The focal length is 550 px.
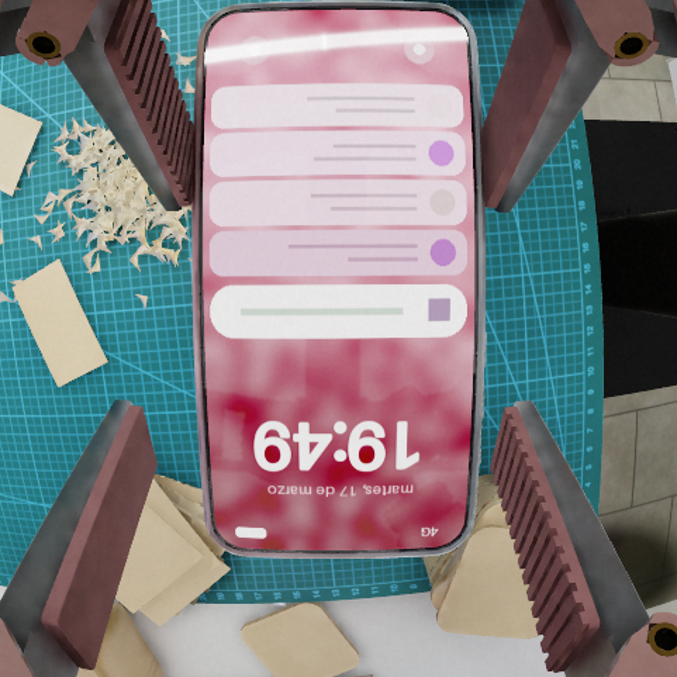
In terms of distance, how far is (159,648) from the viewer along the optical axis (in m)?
0.28

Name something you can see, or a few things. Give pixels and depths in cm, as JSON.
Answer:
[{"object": "phone", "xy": [375, 410], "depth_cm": 13.7}]

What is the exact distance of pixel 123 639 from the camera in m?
0.25

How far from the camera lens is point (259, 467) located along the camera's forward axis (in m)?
0.14

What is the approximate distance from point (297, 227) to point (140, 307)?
0.14 metres

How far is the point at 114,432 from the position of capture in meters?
0.11

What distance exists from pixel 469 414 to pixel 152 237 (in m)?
0.17

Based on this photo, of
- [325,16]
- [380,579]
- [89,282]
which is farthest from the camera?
[380,579]

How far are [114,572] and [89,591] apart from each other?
0.49 inches

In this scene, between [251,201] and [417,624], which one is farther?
[417,624]

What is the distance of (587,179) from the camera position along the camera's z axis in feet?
0.78

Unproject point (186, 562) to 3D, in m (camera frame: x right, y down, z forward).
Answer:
(-0.073, 0.111, 0.247)

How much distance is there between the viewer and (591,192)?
23.8 centimetres

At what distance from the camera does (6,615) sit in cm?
6.9

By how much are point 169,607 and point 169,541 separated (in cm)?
4.4

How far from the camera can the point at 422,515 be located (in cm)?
14.2

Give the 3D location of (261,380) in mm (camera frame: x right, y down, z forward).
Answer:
(-19, 11, 136)

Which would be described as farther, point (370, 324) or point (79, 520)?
point (370, 324)
